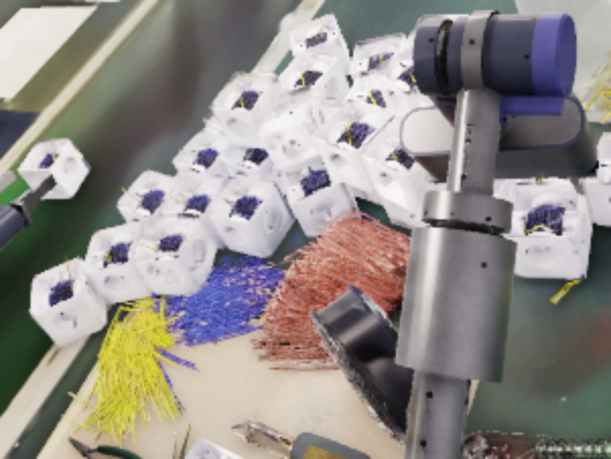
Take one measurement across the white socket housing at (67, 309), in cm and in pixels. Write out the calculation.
Actual size ≈ 10.6 cm
Edges: (47, 270), (82, 336)
Size in pixels = sqrt((82 - 47)^2 + (336 - 270)^2) = 75 px
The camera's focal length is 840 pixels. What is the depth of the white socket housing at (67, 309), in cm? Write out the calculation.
Depth = focal length * actual size / size in pixels = 840 * 10.6 / 75 = 118.7 cm
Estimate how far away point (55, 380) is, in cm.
112.8
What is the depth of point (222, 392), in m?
1.00
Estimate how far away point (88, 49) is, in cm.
179.7
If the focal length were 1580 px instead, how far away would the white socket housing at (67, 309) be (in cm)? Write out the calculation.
Depth = focal length * actual size / size in pixels = 1580 * 10.6 / 75 = 223.3 cm
